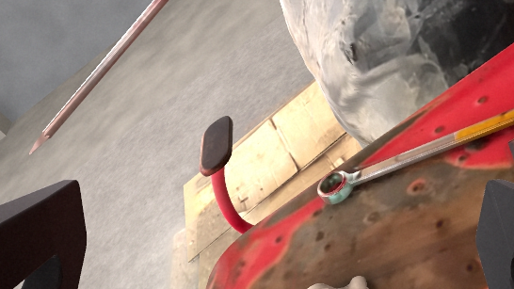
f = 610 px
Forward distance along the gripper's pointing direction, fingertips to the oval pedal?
13.5 inches.
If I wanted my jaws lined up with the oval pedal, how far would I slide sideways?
Left by 1.4 inches.
